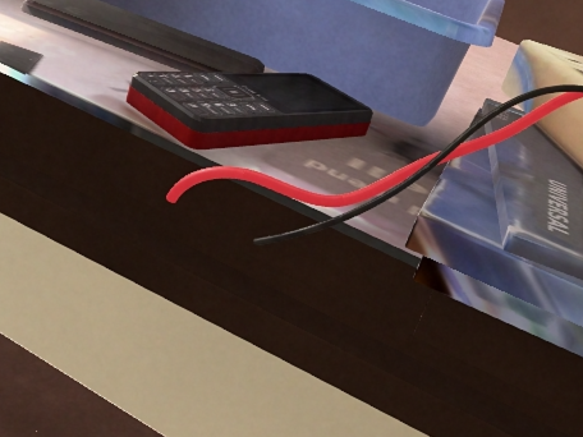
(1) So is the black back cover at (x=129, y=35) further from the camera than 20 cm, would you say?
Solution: yes
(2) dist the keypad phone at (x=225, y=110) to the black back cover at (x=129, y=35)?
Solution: 10.1 cm
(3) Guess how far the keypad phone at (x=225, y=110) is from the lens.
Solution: 30.6 cm
